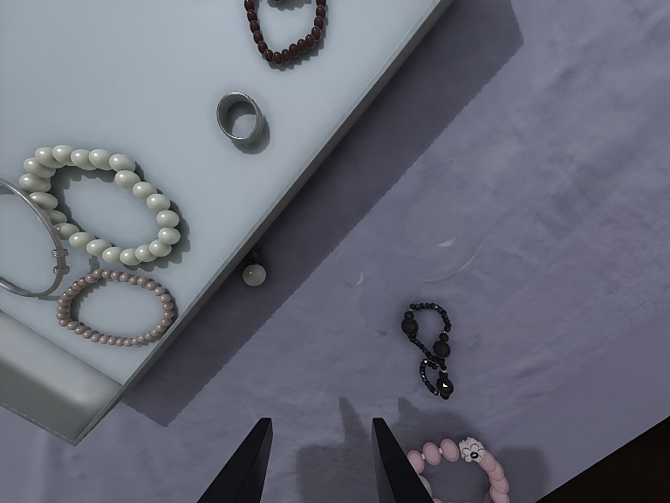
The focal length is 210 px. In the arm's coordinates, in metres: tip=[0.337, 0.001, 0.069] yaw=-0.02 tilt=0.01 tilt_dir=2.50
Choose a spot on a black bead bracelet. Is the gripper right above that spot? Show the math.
Black bead bracelet: pixel (439, 359)
Where the gripper would land: (328, 331)
Gap right in the picture ≈ 0.074 m
Gap up in the picture ≈ -0.017 m
Picture right, in the arm's axes = (cos(yaw), sin(yaw)) = (cos(-0.02), sin(-0.02)) = (1.000, -0.020)
Picture up, in the arm's axes = (-sin(yaw), cos(yaw)) = (0.020, 1.000)
Move = gap right × picture right + gap up × picture up = 0.074 × (1.000, -0.020) + (-0.017) × (0.020, 1.000) = (0.074, -0.018) m
Goal = tip + move = (0.337, 0.001) + (0.074, -0.018) = (0.411, -0.017) m
Distance to move = √(0.074² + (-0.018)²) = 0.076 m
Lined up (within 0.02 m)? 0.076 ≥ 0.02, so no
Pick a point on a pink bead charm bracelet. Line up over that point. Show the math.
Pink bead charm bracelet: pixel (497, 482)
Where the gripper would land: (328, 331)
Gap right in the picture ≈ 0.129 m
Gap up in the picture ≈ -0.123 m
Picture right, in the arm's axes = (cos(yaw), sin(yaw)) = (cos(-0.02), sin(-0.02)) = (1.000, -0.020)
Picture up, in the arm's axes = (-sin(yaw), cos(yaw)) = (0.020, 1.000)
Move = gap right × picture right + gap up × picture up = 0.129 × (1.000, -0.020) + (-0.123) × (0.020, 1.000) = (0.127, -0.126) m
Goal = tip + move = (0.337, 0.001) + (0.127, -0.126) = (0.464, -0.125) m
Distance to move = √(0.127² + (-0.126)²) = 0.179 m
Lined up to begin with (within 0.02 m)? 0.179 ≥ 0.02, so no
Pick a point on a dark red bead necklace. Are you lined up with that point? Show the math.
Dark red bead necklace: pixel (317, 34)
Where the gripper would land: (328, 331)
Gap right in the picture ≈ -0.003 m
Gap up in the picture ≈ 0.163 m
Picture right, in the arm's axes = (cos(yaw), sin(yaw)) = (cos(-0.02), sin(-0.02)) = (1.000, -0.020)
Picture up, in the arm's axes = (-sin(yaw), cos(yaw)) = (0.020, 1.000)
Move = gap right × picture right + gap up × picture up = -0.003 × (1.000, -0.020) + 0.163 × (0.020, 1.000) = (0.000, 0.163) m
Goal = tip + move = (0.337, 0.001) + (0.000, 0.163) = (0.337, 0.164) m
Distance to move = √(0.000² + 0.163²) = 0.163 m
Lined up (within 0.02 m)? 0.163 ≥ 0.02, so no
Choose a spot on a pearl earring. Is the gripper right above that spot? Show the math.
Pearl earring: pixel (251, 272)
Where the gripper would land: (328, 331)
Gap right in the picture ≈ -0.043 m
Gap up in the picture ≈ 0.047 m
Picture right, in the arm's axes = (cos(yaw), sin(yaw)) = (cos(-0.02), sin(-0.02)) = (1.000, -0.020)
Picture up, in the arm's axes = (-sin(yaw), cos(yaw)) = (0.020, 1.000)
Move = gap right × picture right + gap up × picture up = -0.043 × (1.000, -0.020) + 0.047 × (0.020, 1.000) = (-0.042, 0.048) m
Goal = tip + move = (0.337, 0.001) + (-0.042, 0.048) = (0.295, 0.049) m
Distance to move = √((-0.042)² + 0.048²) = 0.064 m
Lined up (within 0.02 m)? 0.064 ≥ 0.02, so no
